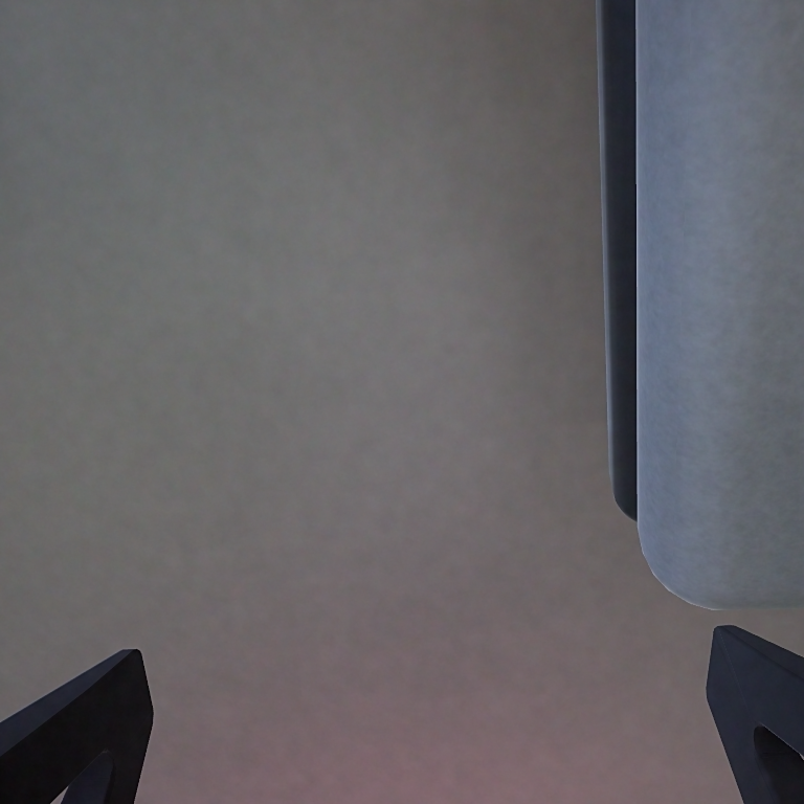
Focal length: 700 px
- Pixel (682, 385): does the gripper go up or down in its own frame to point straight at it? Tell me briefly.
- The gripper should go down.
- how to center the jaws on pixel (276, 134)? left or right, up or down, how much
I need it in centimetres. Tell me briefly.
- 8.3 centimeters left and 8.4 centimeters up, then it's aligned.
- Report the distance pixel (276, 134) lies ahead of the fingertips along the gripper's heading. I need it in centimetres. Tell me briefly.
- About 40.5 centimeters along the axis.
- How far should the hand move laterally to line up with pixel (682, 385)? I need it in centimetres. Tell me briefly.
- 12.1 centimeters right.
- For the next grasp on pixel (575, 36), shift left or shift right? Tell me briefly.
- Right, I think.
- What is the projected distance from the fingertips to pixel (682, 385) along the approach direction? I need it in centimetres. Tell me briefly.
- Close to 20.2 centimeters.
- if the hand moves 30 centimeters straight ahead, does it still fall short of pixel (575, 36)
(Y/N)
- Y
